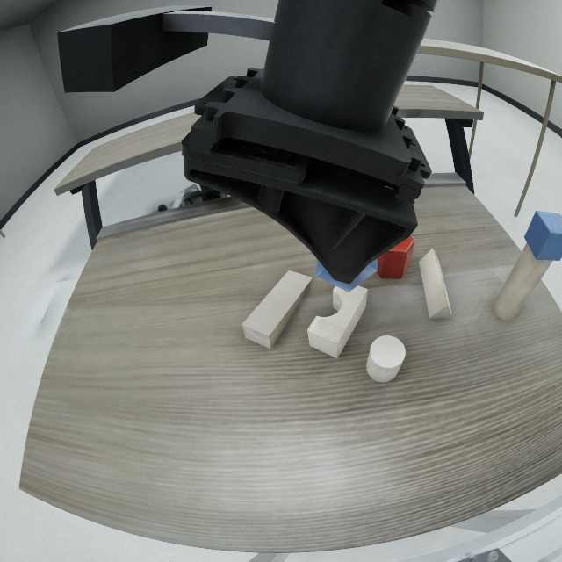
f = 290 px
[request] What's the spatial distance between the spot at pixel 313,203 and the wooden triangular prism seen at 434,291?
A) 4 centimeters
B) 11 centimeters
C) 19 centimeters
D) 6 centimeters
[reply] C)
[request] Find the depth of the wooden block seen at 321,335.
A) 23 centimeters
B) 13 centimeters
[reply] A)
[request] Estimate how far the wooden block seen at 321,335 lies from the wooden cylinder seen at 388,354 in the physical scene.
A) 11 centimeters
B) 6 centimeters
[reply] B)
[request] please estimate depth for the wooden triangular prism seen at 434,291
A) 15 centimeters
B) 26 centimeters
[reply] B)
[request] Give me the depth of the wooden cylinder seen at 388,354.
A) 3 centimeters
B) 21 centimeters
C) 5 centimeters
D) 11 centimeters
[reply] B)
